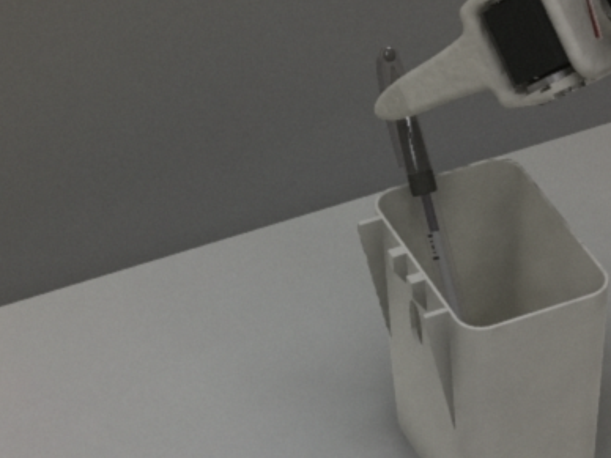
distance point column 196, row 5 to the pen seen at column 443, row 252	0.70 m
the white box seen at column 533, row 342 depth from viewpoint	1.06 m
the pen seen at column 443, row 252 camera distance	1.11 m
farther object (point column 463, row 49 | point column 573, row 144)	Point column 573, row 144
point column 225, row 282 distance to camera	1.25 m
